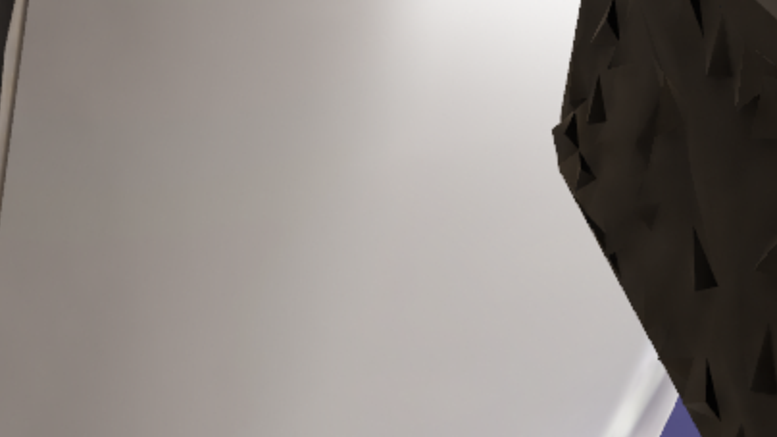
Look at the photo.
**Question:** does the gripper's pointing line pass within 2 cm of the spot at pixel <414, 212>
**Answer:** no

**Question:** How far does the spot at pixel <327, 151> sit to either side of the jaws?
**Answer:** 1.4 cm right

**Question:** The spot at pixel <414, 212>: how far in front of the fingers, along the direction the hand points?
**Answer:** around 5.2 cm

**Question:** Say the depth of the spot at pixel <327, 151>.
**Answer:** around 14.0 cm

